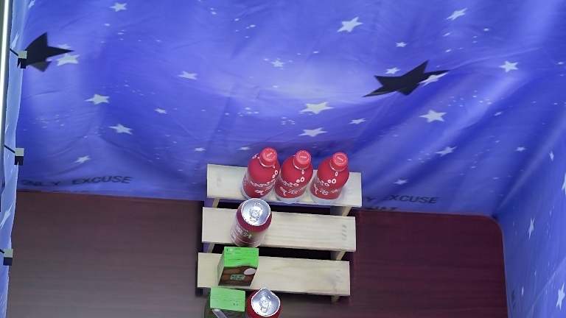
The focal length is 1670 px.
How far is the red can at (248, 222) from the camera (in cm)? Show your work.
True span ≈ 6.6 cm
Edge pixels: (234, 216), (267, 230)
Span in the image = √((267 − 234)² + (230 − 216)²) = 36 px
Distance from the camera = focal length × true span / span in the image = 1670 × 6.6 / 36 = 306.2 cm
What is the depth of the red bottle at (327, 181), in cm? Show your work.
True span ≈ 5.4 cm
Edge pixels: (315, 175), (341, 188)
Span in the image = √((341 − 315)² + (188 − 175)²) = 29 px
Distance from the camera = focal length × true span / span in the image = 1670 × 5.4 / 29 = 311.0 cm
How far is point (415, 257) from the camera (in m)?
3.337
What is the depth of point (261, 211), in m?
3.072
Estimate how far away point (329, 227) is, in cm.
320.4
